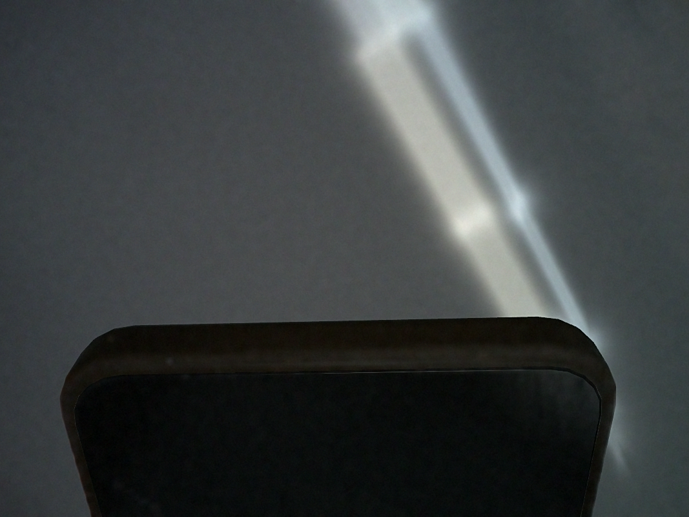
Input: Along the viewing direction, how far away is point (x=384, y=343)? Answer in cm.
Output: 8.3 cm.
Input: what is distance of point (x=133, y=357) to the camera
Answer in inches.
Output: 3.2 in.
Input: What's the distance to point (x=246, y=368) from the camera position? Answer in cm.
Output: 8.2 cm.
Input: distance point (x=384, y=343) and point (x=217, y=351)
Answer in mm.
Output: 22 mm.
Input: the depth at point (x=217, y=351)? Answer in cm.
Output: 8.3 cm.
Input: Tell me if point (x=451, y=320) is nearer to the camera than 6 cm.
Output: No.
